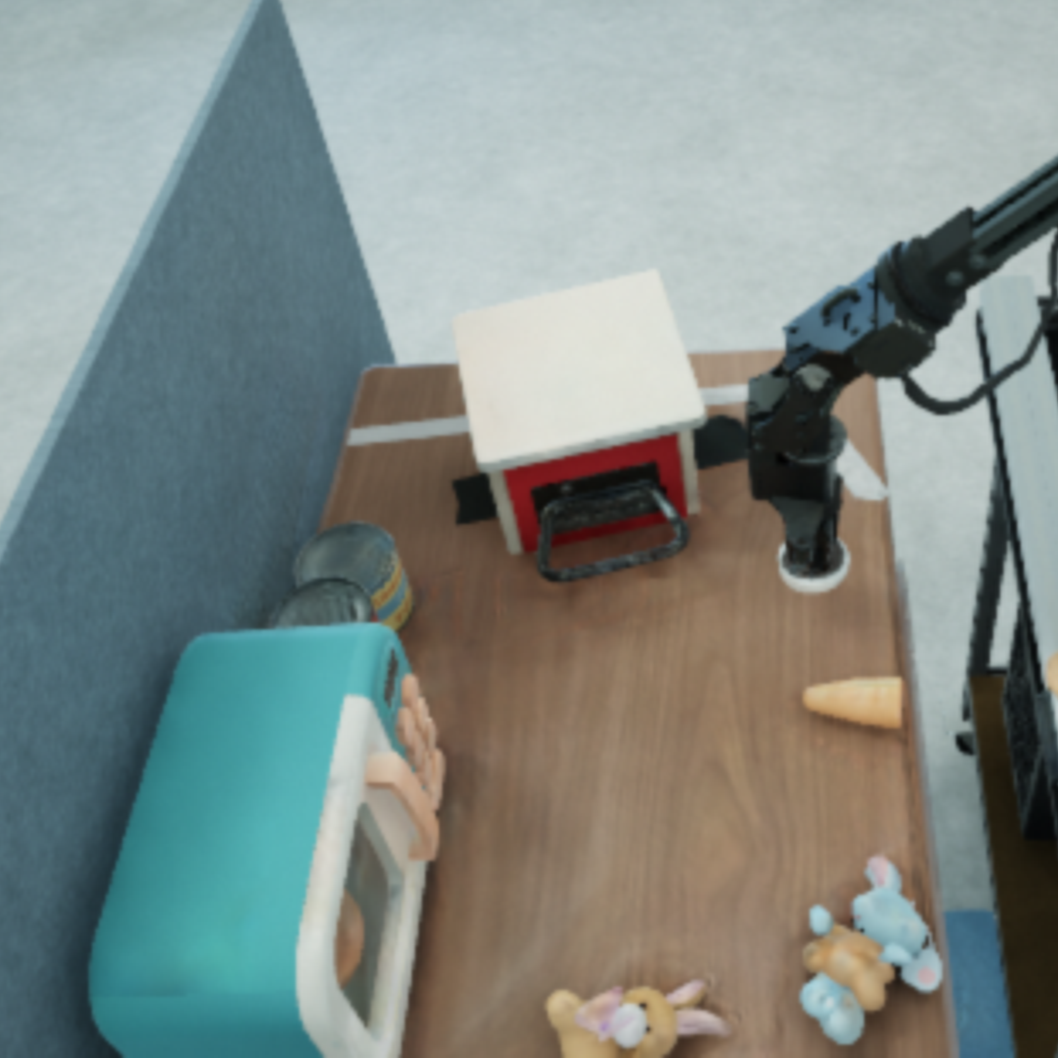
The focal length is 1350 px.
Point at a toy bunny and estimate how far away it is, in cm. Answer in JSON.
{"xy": [658, 1015], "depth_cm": 68.8}
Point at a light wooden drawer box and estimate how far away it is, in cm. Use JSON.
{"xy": [634, 355], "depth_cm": 90.1}
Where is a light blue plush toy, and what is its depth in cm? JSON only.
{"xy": [838, 991], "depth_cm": 69.3}
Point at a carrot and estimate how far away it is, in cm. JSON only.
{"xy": [858, 702], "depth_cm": 80.2}
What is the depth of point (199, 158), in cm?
78.6
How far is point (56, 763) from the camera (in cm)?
61.1
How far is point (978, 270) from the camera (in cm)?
64.3
